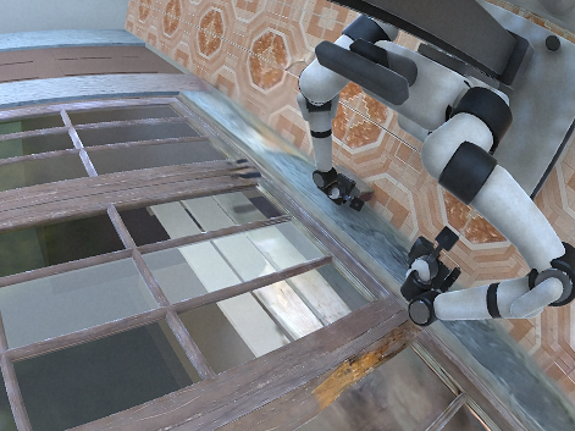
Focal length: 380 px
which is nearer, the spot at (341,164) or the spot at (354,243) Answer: The spot at (354,243).
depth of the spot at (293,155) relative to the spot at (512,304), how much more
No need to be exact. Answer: Approx. 1.1 m.
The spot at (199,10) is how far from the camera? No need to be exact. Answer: Approx. 2.2 m.
